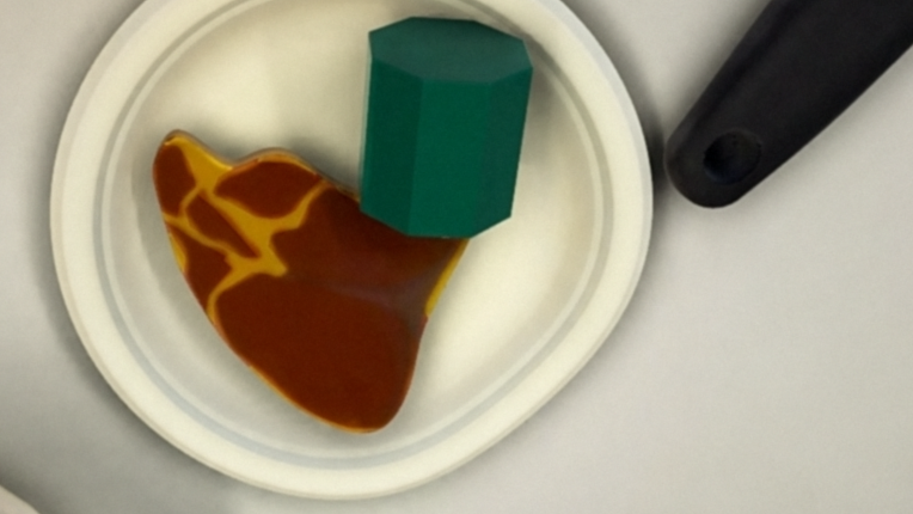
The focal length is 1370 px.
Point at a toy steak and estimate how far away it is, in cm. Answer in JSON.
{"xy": [330, 280], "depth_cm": 35.3}
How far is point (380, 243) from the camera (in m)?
0.351
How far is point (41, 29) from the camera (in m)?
0.336
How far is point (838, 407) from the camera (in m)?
0.401
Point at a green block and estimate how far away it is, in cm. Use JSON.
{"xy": [471, 71], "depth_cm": 30.8}
